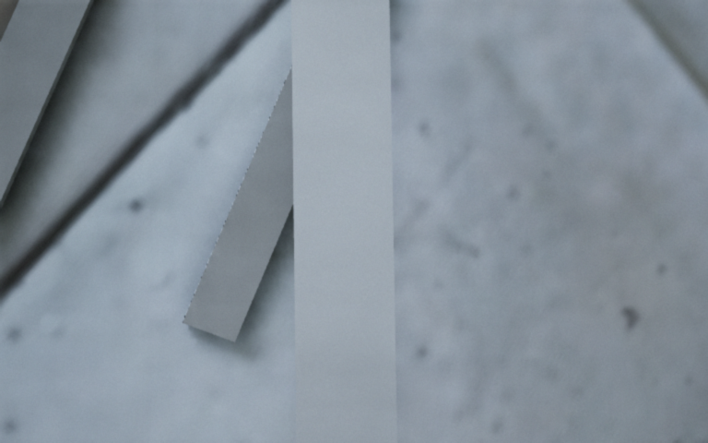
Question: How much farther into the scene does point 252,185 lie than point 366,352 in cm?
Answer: roughly 5.9 centimetres

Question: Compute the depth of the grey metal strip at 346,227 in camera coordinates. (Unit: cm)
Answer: roughly 7.5 centimetres

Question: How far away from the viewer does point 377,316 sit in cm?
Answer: roughly 7.5 centimetres

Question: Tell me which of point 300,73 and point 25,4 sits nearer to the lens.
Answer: point 300,73

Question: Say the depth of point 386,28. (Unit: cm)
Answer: roughly 7.6 centimetres

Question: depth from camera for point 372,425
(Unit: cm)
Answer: roughly 7.4 centimetres

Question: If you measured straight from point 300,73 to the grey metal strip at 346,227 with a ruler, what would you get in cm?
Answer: roughly 1.9 centimetres

